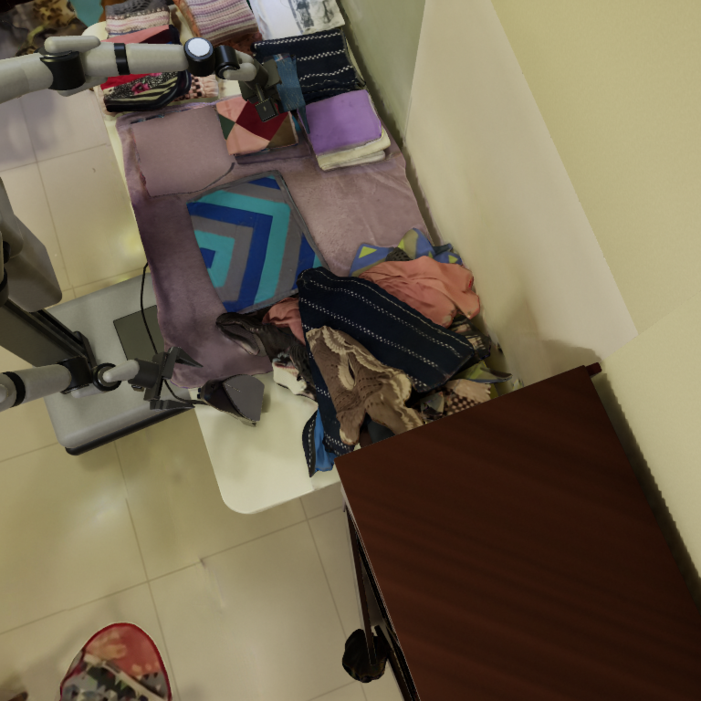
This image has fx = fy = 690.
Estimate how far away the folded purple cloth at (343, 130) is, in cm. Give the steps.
Physical size ≈ 15.5 cm
Edges: (333, 96), (349, 149)
Size in the image = √((349 - 333)² + (149 - 96)²) = 55 px
Depth = focal length × physical size / size in the image = 690 × 15.5 / 55 = 194.5 cm
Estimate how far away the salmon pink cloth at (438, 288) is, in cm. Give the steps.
Physical size ≈ 25.2 cm
Edges: (393, 261), (479, 312)
Size in the image = √((479 - 393)² + (312 - 261)²) = 100 px
Depth = focal length × physical size / size in the image = 690 × 25.2 / 100 = 173.9 cm
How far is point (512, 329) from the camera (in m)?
1.583
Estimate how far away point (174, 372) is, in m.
1.714
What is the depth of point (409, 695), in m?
1.638
